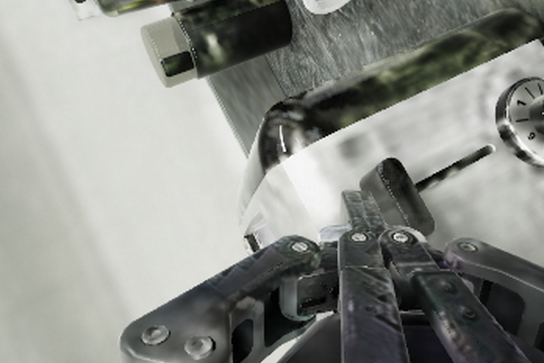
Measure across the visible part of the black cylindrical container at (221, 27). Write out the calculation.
Physical span: about 7.9 cm
Edge pixels: (213, 0), (234, 65)
Apparent span = sqrt((234 - 213)^2 + (65 - 0)^2) = 68 px
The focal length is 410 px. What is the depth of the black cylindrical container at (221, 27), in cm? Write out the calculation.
Distance from the camera = focal length * physical span / apparent span = 410 * 7.9 / 68 = 47.6 cm
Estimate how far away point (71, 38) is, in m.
0.618
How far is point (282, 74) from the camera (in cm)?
62.7
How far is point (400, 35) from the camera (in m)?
0.353
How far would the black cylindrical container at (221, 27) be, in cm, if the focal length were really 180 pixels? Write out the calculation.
Distance from the camera = focal length * physical span / apparent span = 180 * 7.9 / 68 = 20.9 cm
